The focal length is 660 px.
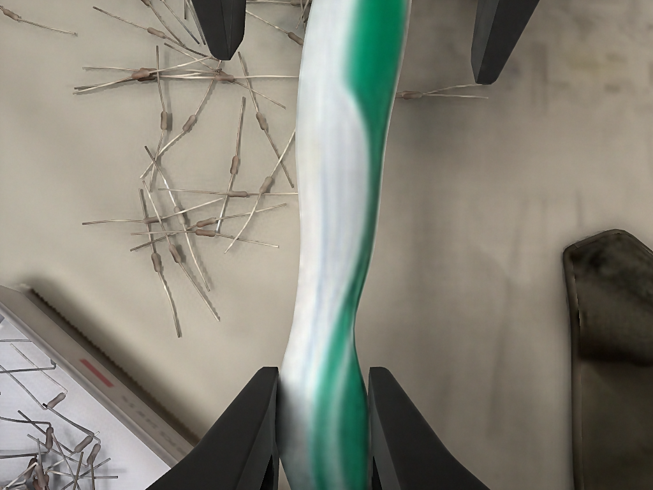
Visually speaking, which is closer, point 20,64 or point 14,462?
point 14,462

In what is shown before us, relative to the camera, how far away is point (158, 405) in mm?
226

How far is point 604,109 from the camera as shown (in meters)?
0.25

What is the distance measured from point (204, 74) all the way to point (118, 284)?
0.09 metres

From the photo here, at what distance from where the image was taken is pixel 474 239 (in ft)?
0.78

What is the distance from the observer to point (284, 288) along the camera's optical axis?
0.23 meters

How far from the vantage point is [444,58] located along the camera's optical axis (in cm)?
25.2

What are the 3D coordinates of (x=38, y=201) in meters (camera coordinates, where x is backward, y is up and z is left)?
(-0.242, 0.016, 0.106)

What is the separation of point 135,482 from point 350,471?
14.0cm

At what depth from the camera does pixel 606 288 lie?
21.9 cm

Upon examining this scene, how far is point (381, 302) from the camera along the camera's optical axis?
0.23 meters

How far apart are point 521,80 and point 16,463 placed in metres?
0.23

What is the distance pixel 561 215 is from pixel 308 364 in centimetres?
16.2

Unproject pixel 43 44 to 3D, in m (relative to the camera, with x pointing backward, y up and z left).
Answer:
(-0.256, 0.078, 0.110)

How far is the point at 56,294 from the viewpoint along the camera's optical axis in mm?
235

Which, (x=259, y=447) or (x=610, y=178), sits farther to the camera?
(x=610, y=178)

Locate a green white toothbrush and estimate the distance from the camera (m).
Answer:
(317, 361), 0.105 m

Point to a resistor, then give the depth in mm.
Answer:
(222, 78), 245 mm

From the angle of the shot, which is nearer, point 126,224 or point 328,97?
point 328,97
